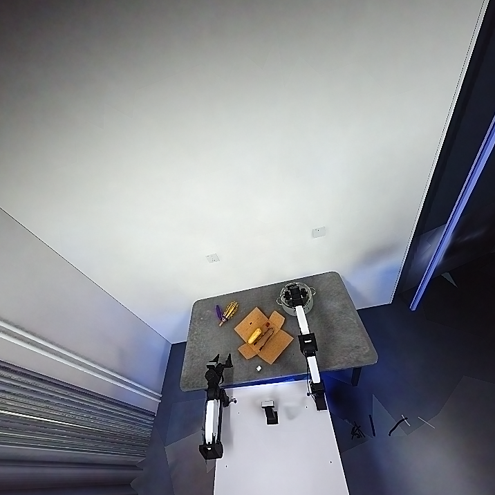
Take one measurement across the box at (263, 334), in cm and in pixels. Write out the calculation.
Real span ≈ 40.8 cm
Opposite edges: (243, 355), (282, 316)
Span in pixels = √((282 − 243)² + (355 − 316)²) = 55 px
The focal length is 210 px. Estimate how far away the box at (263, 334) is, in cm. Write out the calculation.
Depth = focal length × real span / span in pixels = 210 × 40.8 / 55 = 155.8 cm
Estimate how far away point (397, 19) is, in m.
0.845
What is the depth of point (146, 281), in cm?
183.7
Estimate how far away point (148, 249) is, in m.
1.594
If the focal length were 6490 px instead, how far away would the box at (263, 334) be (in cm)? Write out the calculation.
Depth = focal length × real span / span in pixels = 6490 × 40.8 / 55 = 4814.4 cm
